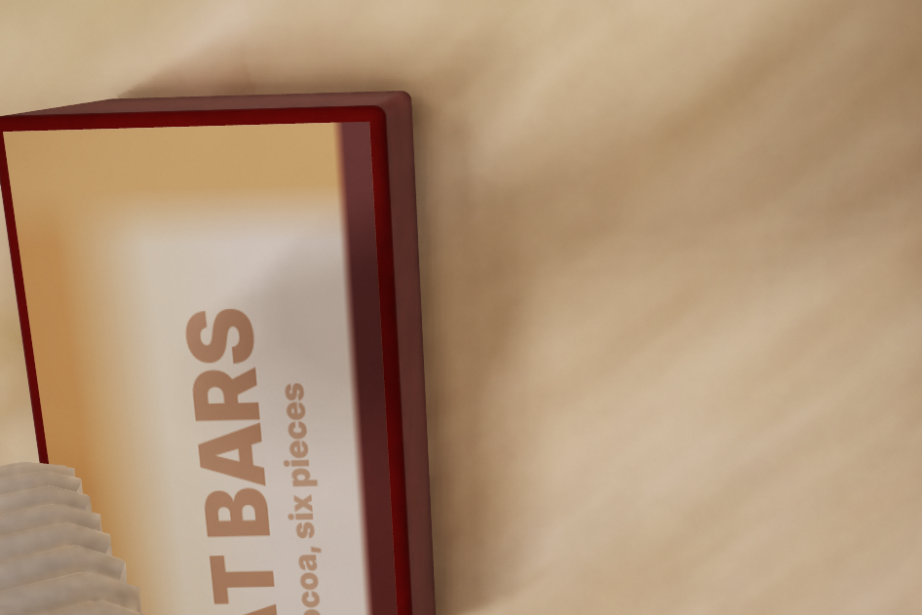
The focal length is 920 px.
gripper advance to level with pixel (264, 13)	3.1 inches
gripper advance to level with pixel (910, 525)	3.1 inches
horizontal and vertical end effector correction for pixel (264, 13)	2.0 inches left / 2.6 inches up
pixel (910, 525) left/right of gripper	Right
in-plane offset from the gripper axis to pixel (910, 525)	3.2 inches right / 1.7 inches down
